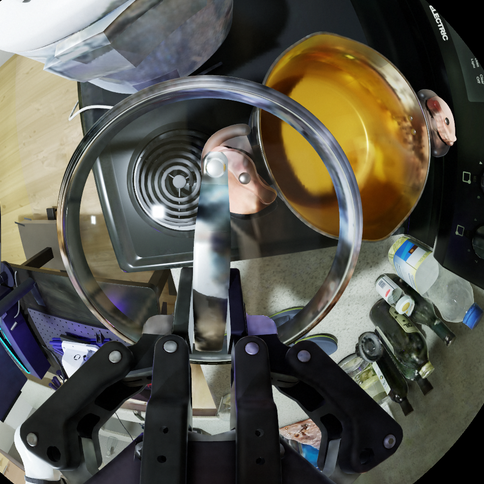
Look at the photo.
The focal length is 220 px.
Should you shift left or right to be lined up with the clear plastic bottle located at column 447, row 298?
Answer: right
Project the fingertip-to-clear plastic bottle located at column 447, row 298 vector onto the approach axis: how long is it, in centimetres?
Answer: 3.2
